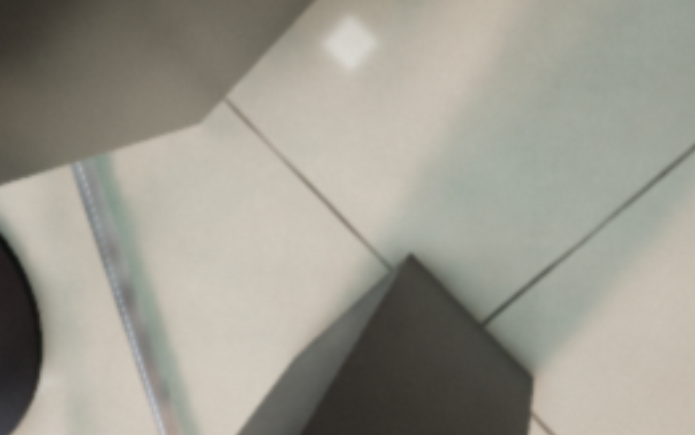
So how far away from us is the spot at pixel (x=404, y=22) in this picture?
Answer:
77.7cm.
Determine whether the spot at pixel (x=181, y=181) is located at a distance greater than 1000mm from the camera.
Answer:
No.
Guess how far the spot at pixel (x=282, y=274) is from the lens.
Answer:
84.4cm.
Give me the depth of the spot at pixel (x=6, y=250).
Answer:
88.7cm.
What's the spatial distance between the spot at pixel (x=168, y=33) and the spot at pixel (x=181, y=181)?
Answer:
33.1cm.
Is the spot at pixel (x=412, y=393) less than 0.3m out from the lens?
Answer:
No.
